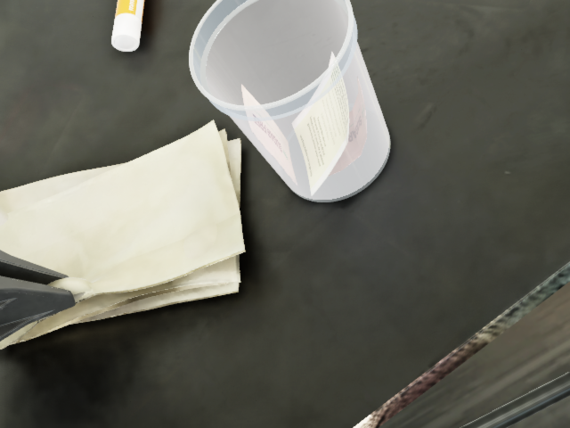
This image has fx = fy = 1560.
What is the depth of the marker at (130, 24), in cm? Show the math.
Actual span: about 1.8 cm
Opposite edges: (114, 23), (141, 26)
Apparent span = sqrt((141 - 114)^2 + (26 - 23)^2) = 27 px
Distance = focal length * actual span / apparent span = 1560 * 1.8 / 27 = 104.0 cm
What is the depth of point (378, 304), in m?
0.85
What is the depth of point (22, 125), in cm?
101.4
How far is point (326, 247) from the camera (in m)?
0.88
